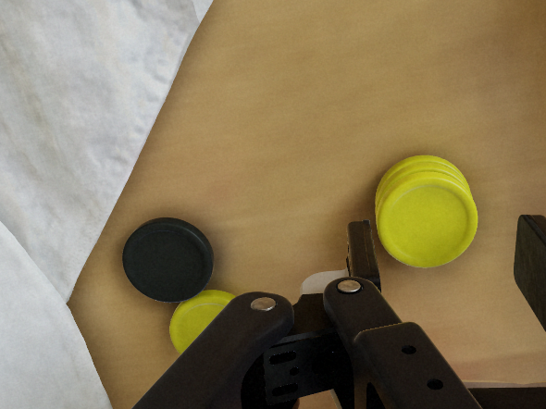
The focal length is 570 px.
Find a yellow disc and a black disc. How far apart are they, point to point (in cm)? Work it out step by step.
Yellow disc: at (386, 185), depth ≈ 18.3 cm
Black disc: at (176, 255), depth ≈ 19.9 cm
Difference in the image plane ≈ 7.6 cm
Depth difference = 19.9 - 18.3 = 1.6 cm
Straight-line distance = √(difference in the image plane² + depth difference²) = √(7.6² + 1.6²) = 7.8 cm
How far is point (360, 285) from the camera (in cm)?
12.2
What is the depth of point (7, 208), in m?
0.191
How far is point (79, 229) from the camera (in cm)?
18.9
